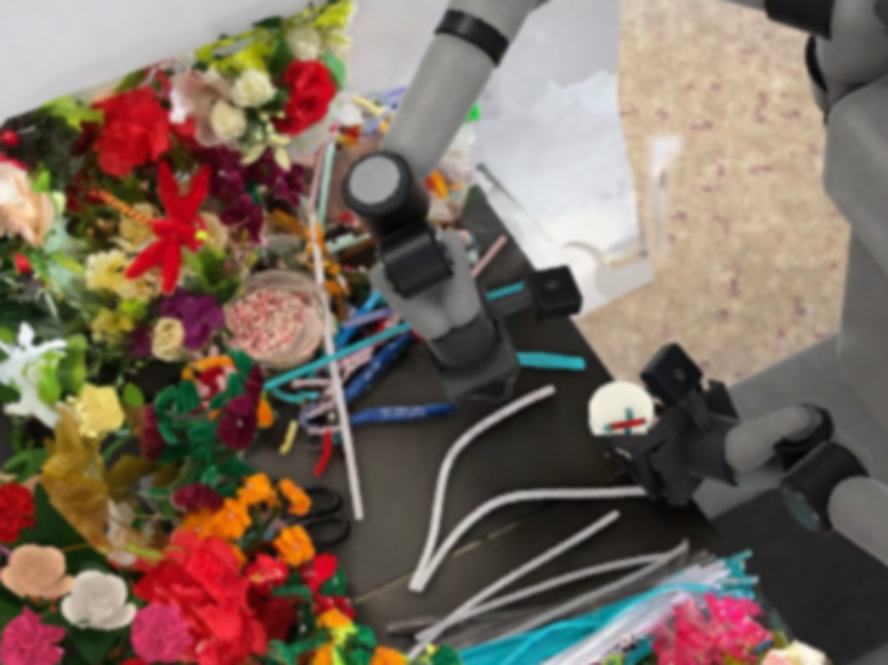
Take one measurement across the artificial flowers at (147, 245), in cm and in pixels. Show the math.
Real span: about 26.0 cm
Opposite edges: (84, 96), (197, 361)
Span in pixels = sqrt((197 - 84)^2 + (361 - 96)^2) = 288 px
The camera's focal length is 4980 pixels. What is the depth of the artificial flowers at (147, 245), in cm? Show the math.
Distance = focal length * real span / span in pixels = 4980 * 26.0 / 288 = 449.6 cm
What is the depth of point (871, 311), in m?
4.470
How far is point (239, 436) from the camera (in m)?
4.314
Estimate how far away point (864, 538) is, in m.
4.223
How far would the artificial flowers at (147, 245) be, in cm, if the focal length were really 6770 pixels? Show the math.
Distance = focal length * real span / span in pixels = 6770 * 26.0 / 288 = 611.2 cm
